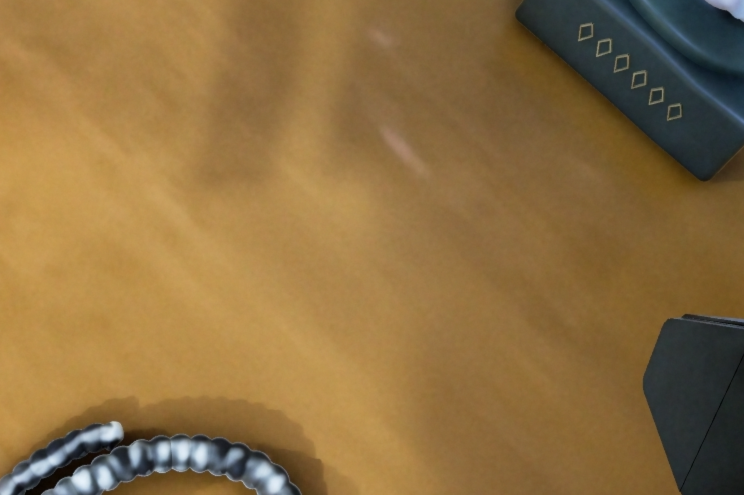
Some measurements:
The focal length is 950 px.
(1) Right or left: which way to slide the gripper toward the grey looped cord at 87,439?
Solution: left
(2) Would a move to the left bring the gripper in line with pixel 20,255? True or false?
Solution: true
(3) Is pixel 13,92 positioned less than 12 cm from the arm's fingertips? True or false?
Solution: false
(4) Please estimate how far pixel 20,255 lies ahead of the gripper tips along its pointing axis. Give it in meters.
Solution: 0.120
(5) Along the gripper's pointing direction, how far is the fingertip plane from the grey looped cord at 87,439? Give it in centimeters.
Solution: 7.2
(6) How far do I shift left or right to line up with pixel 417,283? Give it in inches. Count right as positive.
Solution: +1.6
